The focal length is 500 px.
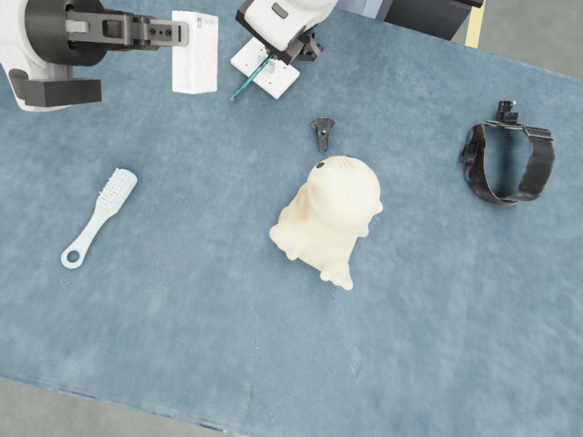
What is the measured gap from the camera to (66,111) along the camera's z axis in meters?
0.785

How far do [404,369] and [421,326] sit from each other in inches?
2.72

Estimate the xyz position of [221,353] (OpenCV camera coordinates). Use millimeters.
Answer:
(-100, 192, 718)

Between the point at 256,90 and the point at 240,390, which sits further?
the point at 256,90

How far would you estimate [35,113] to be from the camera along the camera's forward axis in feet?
2.554

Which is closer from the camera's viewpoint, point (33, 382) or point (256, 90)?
point (33, 382)

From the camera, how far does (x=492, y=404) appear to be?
0.742m

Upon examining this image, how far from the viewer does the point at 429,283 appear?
78.0cm

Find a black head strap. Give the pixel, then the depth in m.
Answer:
(534, 172), 0.721 m

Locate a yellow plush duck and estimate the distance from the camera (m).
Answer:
(308, 236), 0.672 m

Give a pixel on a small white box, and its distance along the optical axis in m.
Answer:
(192, 59), 0.470 m

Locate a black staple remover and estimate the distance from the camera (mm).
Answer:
[323,123], 794 mm

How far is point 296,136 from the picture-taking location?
0.819 metres

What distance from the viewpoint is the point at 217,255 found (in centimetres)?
75.4

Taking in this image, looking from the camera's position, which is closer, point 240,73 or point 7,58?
point 7,58

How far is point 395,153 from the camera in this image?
832 mm

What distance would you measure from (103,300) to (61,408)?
0.836 m

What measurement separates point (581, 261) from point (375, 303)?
355 mm

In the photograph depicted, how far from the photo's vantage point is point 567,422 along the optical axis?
0.748 meters

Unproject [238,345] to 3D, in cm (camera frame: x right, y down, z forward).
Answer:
(-7.6, 18.2, 72.3)

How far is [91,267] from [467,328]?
1.857 feet

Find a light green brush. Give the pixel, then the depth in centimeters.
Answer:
[111, 199], 73.9 centimeters
